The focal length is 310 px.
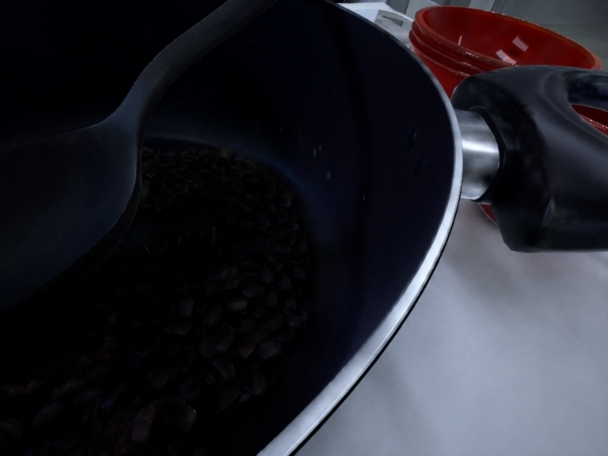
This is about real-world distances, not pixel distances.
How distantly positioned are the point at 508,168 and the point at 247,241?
0.13m

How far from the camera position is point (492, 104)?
0.324ft

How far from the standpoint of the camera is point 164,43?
0.19 meters

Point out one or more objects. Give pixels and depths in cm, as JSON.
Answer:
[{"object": "dark beans", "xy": [181, 172], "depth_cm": 19.9}, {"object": "black cooking spoon", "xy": [60, 194], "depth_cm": 12.9}]

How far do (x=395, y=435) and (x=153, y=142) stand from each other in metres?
0.23

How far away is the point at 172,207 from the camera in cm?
17.7

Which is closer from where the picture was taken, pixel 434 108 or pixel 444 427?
pixel 434 108

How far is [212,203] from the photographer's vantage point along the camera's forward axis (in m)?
0.19

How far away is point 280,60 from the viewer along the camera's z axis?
0.18 metres

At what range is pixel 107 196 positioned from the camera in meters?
0.13

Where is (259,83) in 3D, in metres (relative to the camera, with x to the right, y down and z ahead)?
(-0.028, -0.091, 0.196)

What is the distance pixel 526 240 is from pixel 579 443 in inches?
4.71

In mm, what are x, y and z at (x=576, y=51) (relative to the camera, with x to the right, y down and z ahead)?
(254, -164, 289)

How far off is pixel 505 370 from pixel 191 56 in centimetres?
19.1

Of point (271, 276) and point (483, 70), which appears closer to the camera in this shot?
point (271, 276)

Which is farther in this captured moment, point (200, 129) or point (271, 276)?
point (200, 129)

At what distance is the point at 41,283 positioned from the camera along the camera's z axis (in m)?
0.11

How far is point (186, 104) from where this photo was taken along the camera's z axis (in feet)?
0.72
